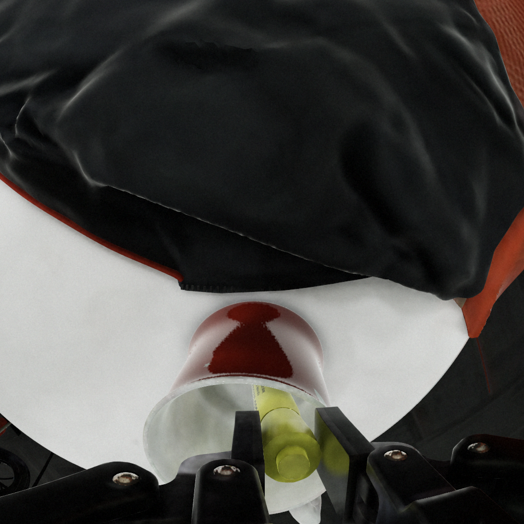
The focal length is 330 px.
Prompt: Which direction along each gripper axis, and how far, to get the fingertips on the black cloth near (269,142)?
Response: Left by 0.2 centimeters / up by 11.4 centimeters / forward by 3.0 centimeters.

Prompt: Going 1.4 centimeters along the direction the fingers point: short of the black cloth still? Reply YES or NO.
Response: YES.

